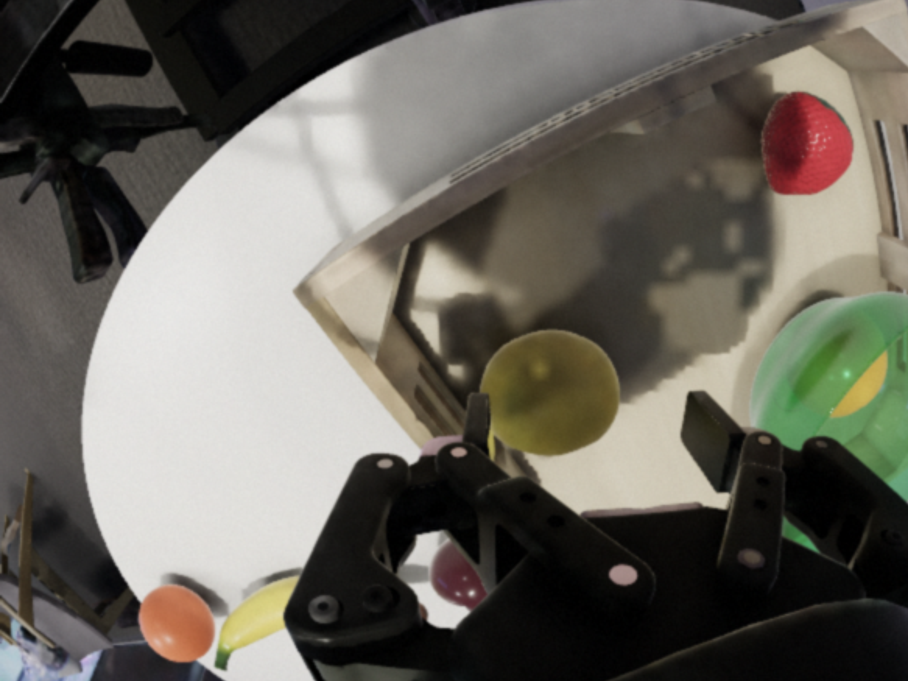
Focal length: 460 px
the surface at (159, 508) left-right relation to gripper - left
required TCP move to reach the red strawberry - right: 88 mm, up: 108 mm, forward: 11 mm
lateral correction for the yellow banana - left: 196 mm
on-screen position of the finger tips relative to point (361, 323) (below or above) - below
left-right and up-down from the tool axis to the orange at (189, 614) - left: 284 mm, down: 220 mm
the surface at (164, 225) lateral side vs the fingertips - left
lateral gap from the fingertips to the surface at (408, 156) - left: 70 mm
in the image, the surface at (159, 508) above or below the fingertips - below
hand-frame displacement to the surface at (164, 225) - left: 195 mm, up: 74 mm, forward: 34 mm
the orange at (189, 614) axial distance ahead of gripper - 33 mm
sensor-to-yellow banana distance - 266 mm
